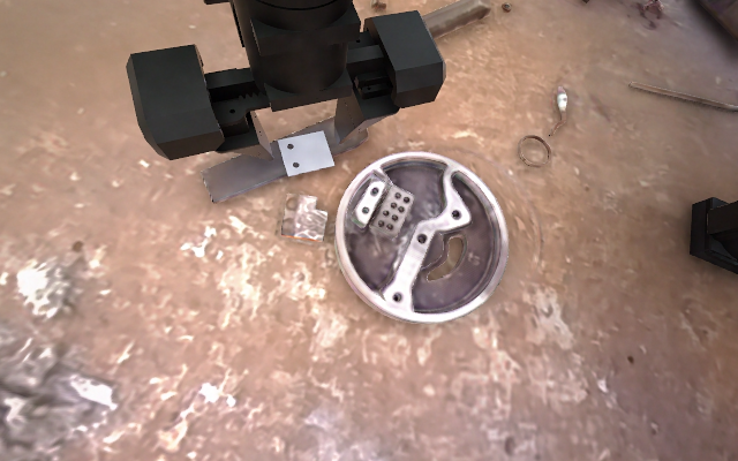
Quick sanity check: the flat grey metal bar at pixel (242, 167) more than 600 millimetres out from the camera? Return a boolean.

False

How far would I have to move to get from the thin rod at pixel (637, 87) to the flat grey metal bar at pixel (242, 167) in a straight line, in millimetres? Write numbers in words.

Four hundred forty-seven millimetres

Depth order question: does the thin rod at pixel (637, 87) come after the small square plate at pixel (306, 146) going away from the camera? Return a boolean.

True

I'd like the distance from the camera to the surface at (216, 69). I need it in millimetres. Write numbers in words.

Three hundred twenty-two millimetres

